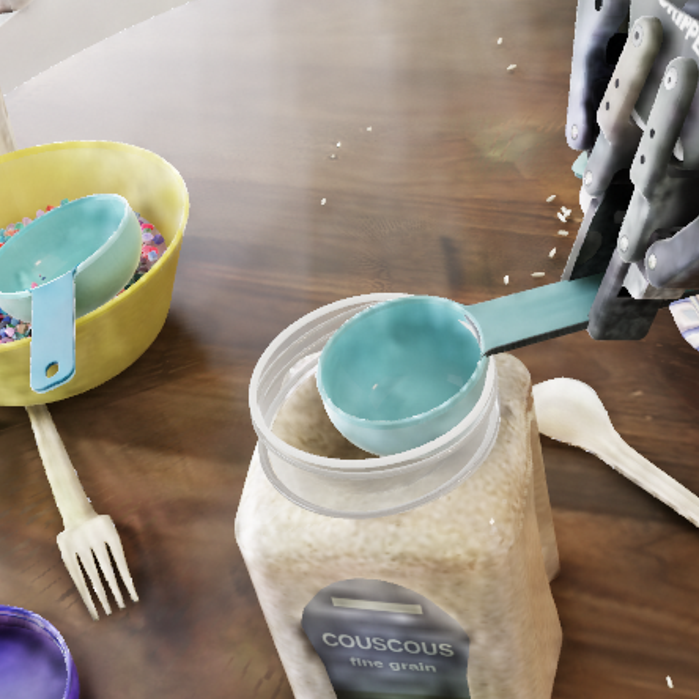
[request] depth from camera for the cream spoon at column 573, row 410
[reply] About 68.6 centimetres.
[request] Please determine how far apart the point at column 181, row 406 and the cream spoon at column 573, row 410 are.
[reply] About 19.6 centimetres.
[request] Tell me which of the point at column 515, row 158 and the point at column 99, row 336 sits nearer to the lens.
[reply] The point at column 99, row 336.
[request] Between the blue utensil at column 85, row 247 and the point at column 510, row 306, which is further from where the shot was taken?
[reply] The blue utensil at column 85, row 247.
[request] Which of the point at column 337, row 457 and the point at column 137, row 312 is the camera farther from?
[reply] The point at column 137, row 312.
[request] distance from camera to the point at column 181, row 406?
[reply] About 74.1 centimetres.
